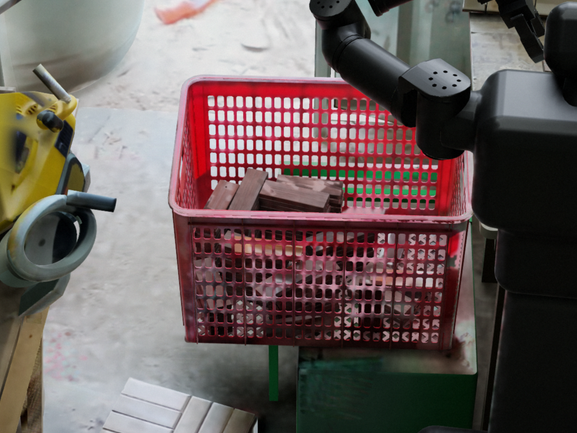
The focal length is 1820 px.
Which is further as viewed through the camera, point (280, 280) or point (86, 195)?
point (280, 280)

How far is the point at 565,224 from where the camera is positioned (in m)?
2.999

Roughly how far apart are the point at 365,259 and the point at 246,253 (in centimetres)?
29.0

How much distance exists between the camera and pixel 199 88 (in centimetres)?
386.8

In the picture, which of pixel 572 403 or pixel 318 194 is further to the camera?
pixel 318 194

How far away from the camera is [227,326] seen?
379.7 cm

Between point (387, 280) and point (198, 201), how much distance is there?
48.6cm

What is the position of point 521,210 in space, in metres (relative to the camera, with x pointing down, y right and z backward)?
(-0.010, 0.385, -2.993)

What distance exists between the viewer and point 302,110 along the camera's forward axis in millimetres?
3901

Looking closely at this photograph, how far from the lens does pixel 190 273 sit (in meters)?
3.690

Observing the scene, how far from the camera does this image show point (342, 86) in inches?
151.54

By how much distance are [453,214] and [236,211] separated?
0.607 m

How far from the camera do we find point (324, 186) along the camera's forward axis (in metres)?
3.996

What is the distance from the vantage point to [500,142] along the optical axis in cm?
291.5

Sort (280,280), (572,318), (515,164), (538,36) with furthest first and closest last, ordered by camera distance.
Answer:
(280,280), (538,36), (572,318), (515,164)

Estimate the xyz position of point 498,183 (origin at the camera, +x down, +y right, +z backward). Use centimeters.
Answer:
(-5.4, 34.3, -296.5)

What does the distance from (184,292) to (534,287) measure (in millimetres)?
881
